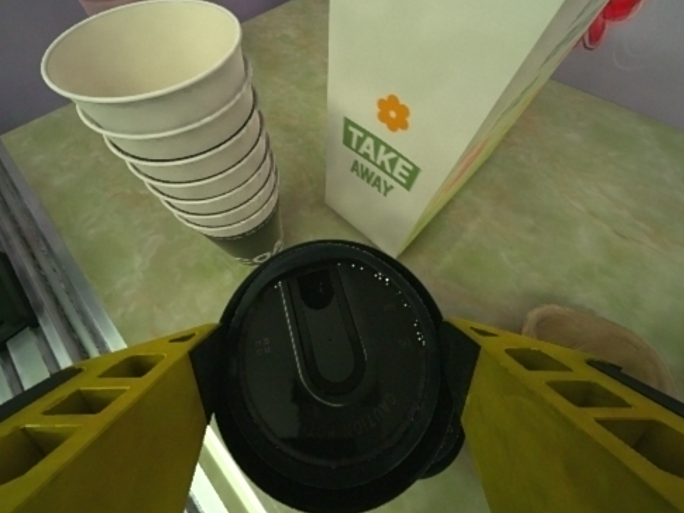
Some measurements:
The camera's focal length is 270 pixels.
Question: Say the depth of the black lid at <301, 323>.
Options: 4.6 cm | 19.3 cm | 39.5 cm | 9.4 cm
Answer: 9.4 cm

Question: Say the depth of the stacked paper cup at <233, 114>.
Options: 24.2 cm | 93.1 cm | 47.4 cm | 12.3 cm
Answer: 12.3 cm

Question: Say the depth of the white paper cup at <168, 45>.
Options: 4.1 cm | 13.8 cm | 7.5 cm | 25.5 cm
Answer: 13.8 cm

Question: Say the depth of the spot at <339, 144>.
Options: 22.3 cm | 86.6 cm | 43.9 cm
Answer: 22.3 cm

